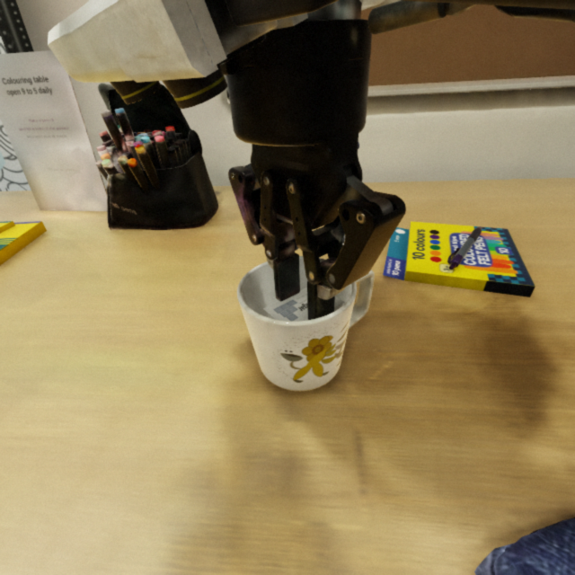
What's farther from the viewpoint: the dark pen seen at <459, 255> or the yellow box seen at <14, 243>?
yellow box
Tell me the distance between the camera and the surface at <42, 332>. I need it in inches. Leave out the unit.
14.2
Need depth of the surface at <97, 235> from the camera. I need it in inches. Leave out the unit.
22.7
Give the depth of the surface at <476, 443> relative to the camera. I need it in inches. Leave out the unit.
9.2
